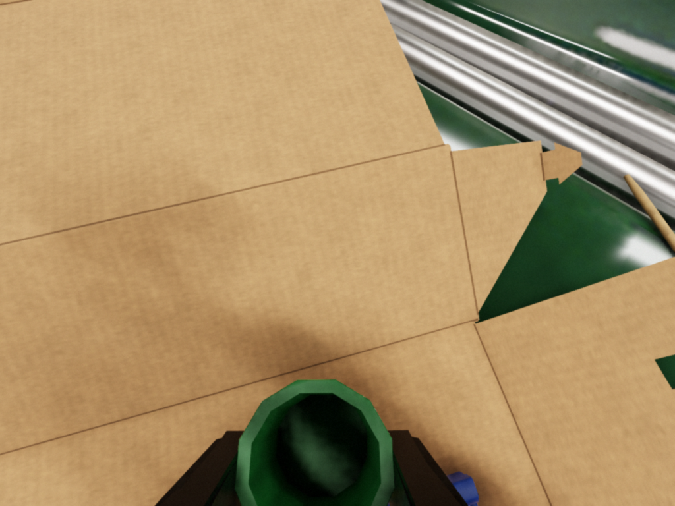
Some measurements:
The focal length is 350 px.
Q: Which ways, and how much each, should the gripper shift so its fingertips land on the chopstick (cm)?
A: 20.4 centimeters to the right, 6.9 centimeters up, 10.0 centimeters forward
